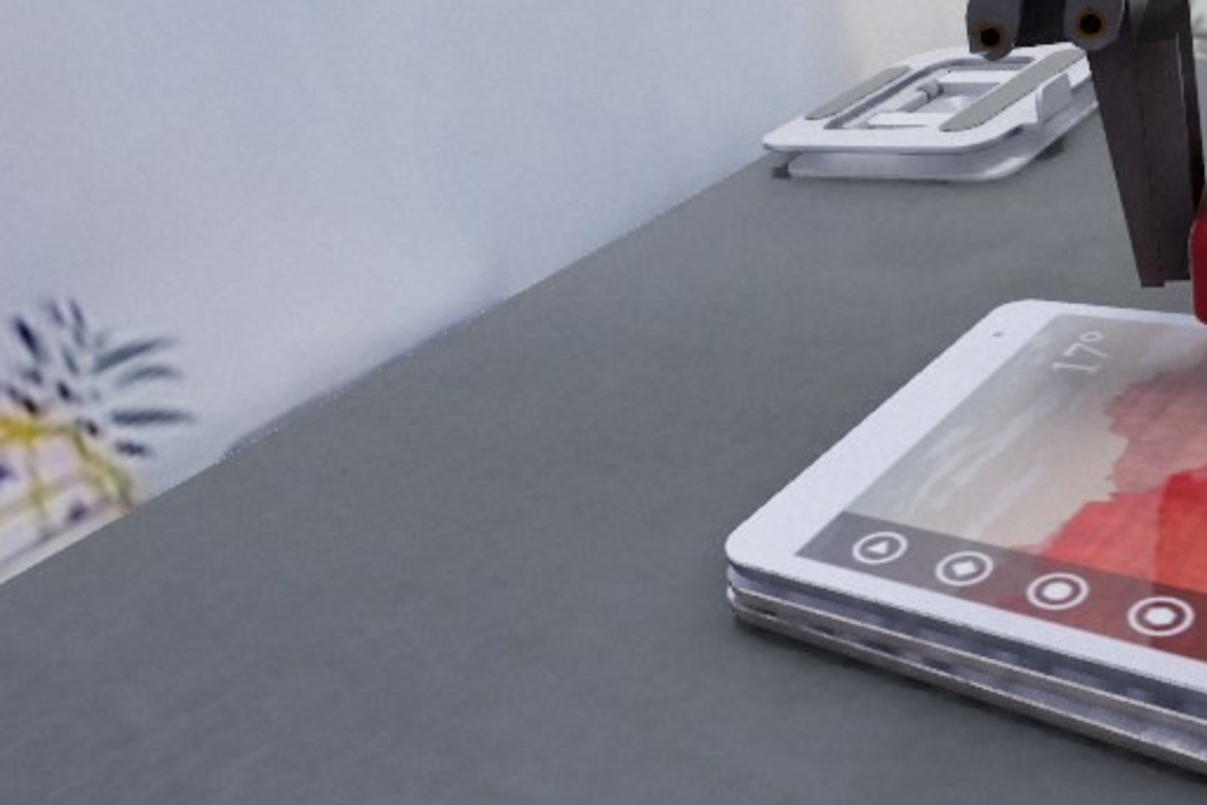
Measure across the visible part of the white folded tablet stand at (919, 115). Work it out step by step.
True size ≈ 13.1 cm
Endpoints: (790, 121), (1093, 108)
Apparent size = √((1093 - 790)² + (121 - 108)²) = 303 px
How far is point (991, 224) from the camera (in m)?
0.476
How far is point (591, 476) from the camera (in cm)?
36.8
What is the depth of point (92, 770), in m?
0.293
